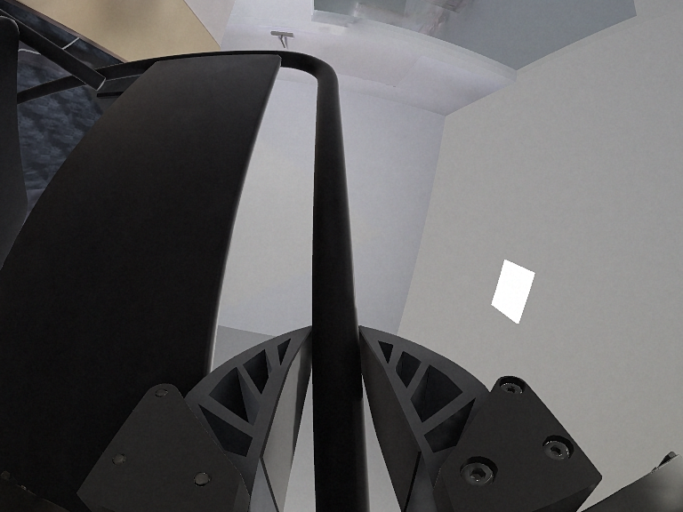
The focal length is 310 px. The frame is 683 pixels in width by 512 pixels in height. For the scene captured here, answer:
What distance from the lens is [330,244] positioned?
12.1 centimetres

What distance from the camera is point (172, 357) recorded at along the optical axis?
89 mm

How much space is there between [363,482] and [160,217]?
0.13 m

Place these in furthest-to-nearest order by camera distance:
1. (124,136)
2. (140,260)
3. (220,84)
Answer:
1. (220,84)
2. (124,136)
3. (140,260)

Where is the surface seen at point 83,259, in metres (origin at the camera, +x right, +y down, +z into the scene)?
(-0.111, 0.001, 0.103)

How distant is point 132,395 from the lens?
7.9 centimetres

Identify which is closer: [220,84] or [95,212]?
[95,212]

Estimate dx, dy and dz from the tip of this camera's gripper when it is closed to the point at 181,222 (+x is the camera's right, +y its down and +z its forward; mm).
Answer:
(-66, -51, 3)

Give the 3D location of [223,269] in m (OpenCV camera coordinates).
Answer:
(-0.045, 0.005, 0.115)

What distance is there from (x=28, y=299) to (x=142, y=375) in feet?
0.24

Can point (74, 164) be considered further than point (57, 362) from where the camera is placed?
Yes

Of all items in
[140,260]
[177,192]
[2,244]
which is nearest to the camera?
[140,260]

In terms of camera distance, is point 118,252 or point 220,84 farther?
point 220,84

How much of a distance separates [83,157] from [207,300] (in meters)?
0.14

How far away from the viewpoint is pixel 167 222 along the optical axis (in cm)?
11.9

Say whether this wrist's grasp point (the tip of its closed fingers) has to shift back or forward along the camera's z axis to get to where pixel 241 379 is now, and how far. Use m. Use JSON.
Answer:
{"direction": "back", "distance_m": 0.045}

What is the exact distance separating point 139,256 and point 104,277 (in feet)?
0.06

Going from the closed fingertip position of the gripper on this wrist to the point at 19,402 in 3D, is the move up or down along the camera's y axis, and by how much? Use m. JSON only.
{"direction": "down", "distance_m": 0.018}

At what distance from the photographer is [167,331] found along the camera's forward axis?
0.09 m

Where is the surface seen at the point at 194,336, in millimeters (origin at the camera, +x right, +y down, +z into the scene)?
(-49, 27, 94)

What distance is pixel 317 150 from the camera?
0.527 ft

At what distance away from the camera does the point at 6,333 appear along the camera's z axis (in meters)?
0.07

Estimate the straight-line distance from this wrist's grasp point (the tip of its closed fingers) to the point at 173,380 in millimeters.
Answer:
61

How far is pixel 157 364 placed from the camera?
8.6 cm

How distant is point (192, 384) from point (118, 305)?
0.04 m

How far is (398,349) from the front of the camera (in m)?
0.09

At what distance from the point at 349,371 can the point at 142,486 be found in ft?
0.23
